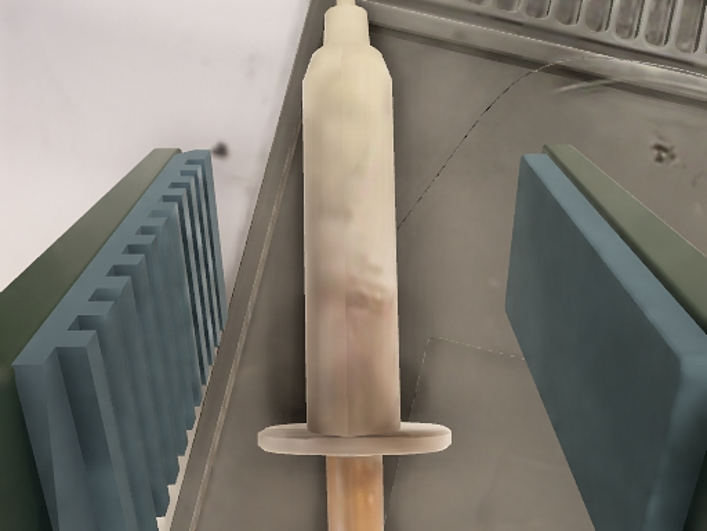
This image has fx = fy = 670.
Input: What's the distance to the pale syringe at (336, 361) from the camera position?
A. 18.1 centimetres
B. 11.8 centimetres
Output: B
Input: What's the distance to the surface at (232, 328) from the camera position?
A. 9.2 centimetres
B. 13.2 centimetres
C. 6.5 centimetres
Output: B
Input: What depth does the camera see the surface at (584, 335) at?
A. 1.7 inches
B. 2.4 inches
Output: B
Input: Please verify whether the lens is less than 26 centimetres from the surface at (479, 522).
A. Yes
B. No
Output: A
